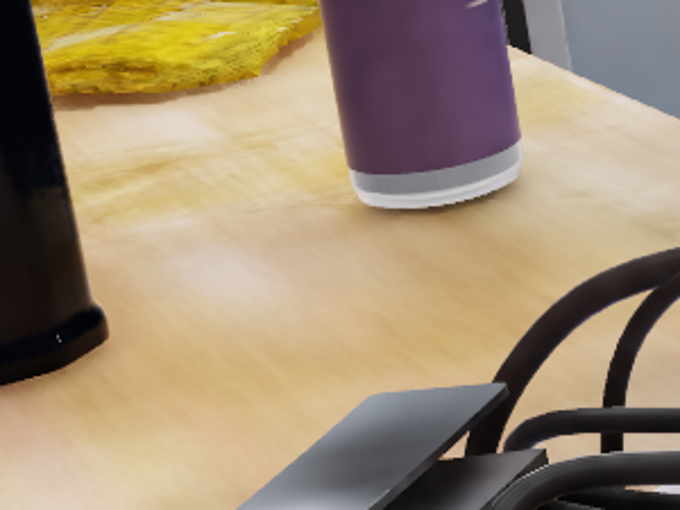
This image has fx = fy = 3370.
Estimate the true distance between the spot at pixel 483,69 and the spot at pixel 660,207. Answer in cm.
6.2
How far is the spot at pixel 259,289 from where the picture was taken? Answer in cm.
82.0
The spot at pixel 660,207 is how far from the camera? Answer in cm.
82.9
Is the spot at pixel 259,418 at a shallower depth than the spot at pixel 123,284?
yes
